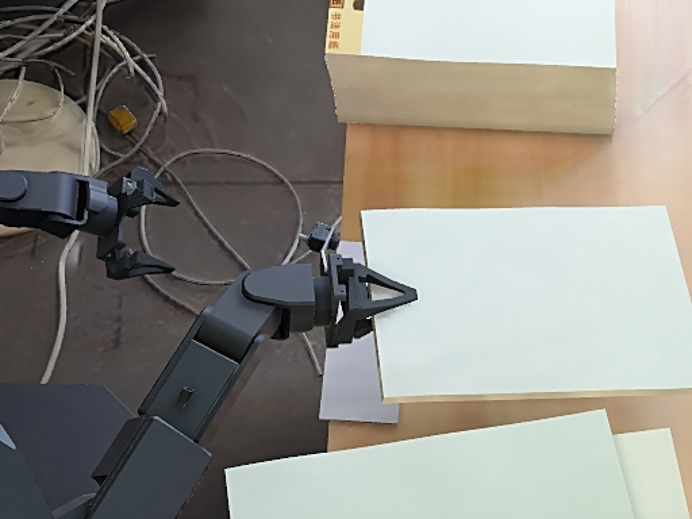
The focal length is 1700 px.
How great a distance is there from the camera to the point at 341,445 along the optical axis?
6.620ft

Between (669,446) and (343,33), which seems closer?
(669,446)

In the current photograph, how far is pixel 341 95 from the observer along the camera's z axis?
2259 millimetres

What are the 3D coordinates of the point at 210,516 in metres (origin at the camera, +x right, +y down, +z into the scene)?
(-0.228, 0.432, 2.844)

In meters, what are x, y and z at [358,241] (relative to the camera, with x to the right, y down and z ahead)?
(0.017, -0.024, 2.188)

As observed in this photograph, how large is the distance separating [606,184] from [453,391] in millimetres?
503

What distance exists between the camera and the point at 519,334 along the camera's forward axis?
1914 millimetres

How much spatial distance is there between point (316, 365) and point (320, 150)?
492mm

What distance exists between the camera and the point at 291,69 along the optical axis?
341.1cm

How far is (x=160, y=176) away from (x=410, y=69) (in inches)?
44.96

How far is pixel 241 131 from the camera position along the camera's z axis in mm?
3320

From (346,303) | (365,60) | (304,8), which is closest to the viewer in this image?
(346,303)

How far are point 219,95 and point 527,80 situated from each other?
1.27 m

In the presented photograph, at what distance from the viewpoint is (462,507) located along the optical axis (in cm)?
160.0

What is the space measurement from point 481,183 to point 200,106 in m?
1.23

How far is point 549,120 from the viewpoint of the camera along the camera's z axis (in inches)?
89.45

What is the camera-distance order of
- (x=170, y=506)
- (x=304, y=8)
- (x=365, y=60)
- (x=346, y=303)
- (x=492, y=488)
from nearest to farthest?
(x=492, y=488) → (x=170, y=506) → (x=346, y=303) → (x=365, y=60) → (x=304, y=8)

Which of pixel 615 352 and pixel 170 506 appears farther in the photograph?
pixel 615 352

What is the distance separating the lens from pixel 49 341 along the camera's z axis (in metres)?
3.05

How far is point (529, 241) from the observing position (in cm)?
199.8

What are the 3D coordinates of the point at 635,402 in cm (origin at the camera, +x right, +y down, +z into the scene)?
(35.0, 17.2, 204.6)

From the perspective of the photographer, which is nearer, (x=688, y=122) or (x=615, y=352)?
(x=615, y=352)

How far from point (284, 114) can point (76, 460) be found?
3.186 feet
